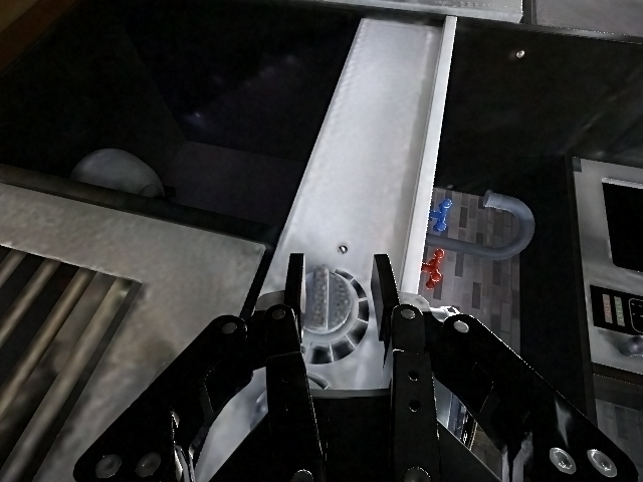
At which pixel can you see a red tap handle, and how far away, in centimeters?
(429, 268), 44.0 centimeters

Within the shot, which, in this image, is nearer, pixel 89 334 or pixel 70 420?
pixel 70 420

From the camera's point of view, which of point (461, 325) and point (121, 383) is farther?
point (121, 383)

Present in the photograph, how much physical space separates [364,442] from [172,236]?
217mm

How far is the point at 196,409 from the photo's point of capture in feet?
0.341

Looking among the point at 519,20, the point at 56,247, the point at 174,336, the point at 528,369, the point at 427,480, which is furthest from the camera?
the point at 519,20

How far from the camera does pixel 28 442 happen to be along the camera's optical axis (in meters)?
0.194

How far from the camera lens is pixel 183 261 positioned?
0.789ft

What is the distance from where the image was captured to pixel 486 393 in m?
0.113

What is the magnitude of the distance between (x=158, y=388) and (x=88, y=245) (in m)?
0.208

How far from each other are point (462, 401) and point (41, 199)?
1.118 feet

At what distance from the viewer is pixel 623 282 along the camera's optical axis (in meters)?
0.363

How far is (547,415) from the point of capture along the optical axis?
8.7 centimetres

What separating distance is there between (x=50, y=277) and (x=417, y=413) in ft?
0.926

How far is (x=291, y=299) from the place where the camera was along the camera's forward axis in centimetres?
13.0

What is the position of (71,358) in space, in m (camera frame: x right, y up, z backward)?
(-0.168, -0.079, -0.216)

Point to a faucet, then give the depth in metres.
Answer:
(472, 250), 0.447 metres

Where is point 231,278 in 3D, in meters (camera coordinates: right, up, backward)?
(-0.065, -0.027, -0.233)

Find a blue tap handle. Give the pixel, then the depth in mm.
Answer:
(434, 214), 478 mm

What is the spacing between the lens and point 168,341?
0.213 metres
